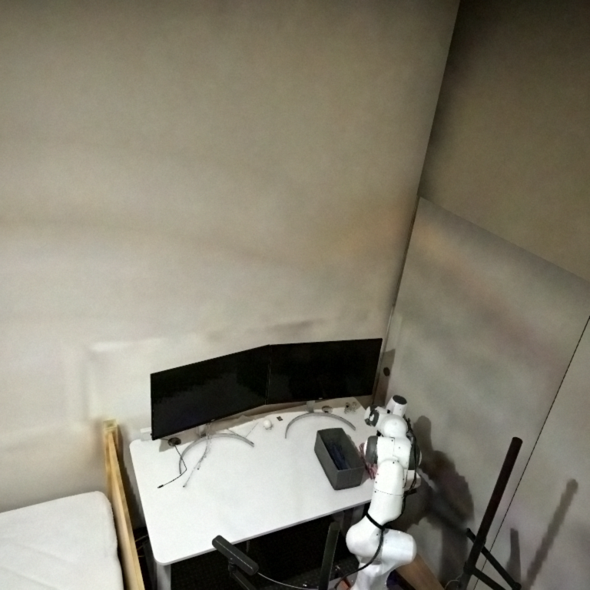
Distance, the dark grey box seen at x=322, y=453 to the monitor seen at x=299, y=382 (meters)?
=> About 0.37 m.
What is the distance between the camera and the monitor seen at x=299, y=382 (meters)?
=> About 2.73 m.
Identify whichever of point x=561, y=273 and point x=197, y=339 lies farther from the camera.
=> Point x=197, y=339.
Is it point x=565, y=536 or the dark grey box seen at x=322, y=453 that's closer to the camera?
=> Point x=565, y=536.
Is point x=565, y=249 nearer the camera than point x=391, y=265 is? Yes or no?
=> Yes.
